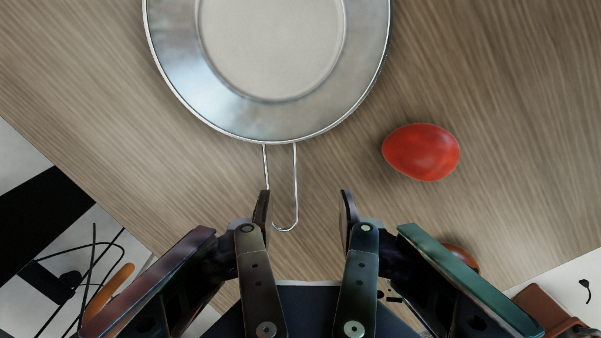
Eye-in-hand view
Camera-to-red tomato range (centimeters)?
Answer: approx. 18.7 centimetres
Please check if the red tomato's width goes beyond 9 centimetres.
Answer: nope
